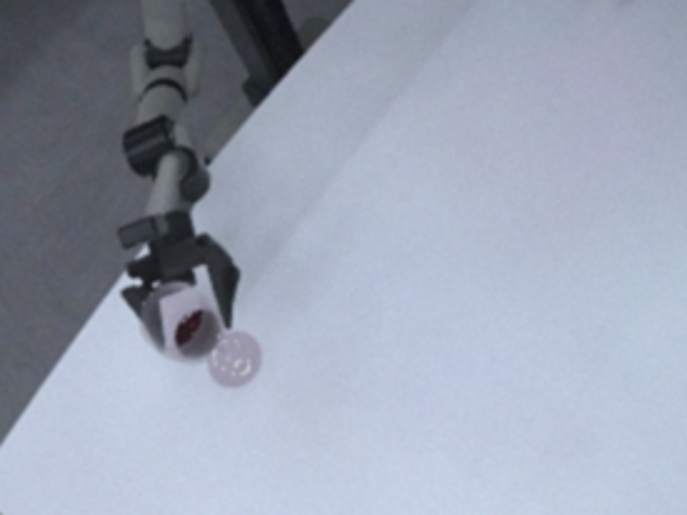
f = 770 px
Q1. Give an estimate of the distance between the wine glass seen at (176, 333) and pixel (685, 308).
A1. approx. 61.6 cm

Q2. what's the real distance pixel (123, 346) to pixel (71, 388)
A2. approx. 9.9 cm

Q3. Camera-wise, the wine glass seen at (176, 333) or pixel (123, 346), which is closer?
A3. the wine glass seen at (176, 333)

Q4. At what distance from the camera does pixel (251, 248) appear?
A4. approx. 104.4 cm

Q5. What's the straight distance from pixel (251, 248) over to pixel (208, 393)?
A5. approx. 20.4 cm

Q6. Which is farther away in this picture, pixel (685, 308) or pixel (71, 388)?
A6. pixel (71, 388)

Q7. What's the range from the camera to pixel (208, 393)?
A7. approx. 98.2 cm

